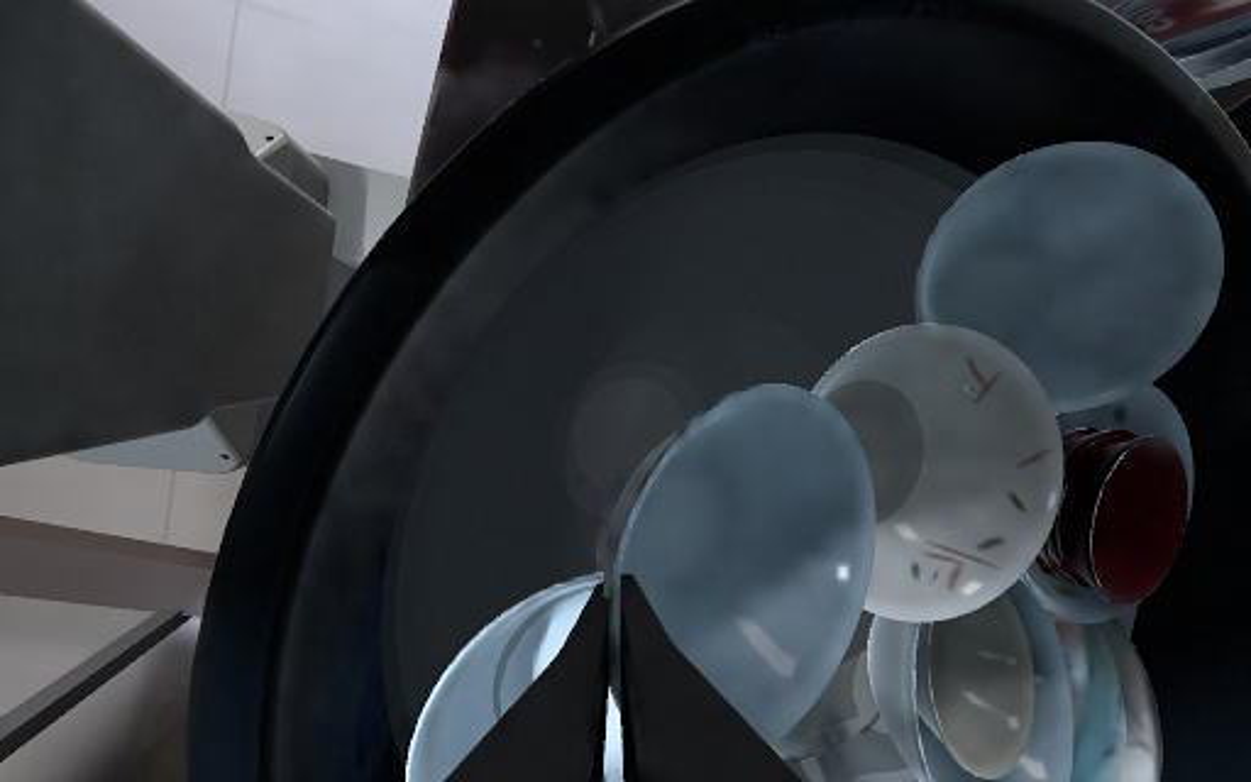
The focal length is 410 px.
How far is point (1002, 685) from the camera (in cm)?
25.6
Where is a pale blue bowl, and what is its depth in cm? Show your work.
Location: (1137, 272)
Edge pixels: (964, 190), (1194, 341)
Span in the image = sqrt((1194 - 964)^2 + (341 - 190)^2) = 275 px
Physical span: about 13.9 cm
Distance from the camera = focal length * physical span / span in the image = 410 * 13.9 / 275 = 20.7 cm
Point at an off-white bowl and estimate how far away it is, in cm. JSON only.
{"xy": [968, 492], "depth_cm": 23.9}
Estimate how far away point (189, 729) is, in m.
0.114
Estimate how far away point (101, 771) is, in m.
0.845
